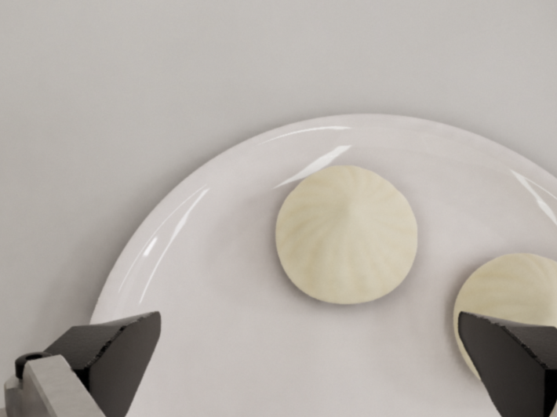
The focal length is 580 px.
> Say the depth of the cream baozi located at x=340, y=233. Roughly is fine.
31 cm
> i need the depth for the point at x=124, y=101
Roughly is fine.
41 cm
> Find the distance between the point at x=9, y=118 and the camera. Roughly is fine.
40 cm
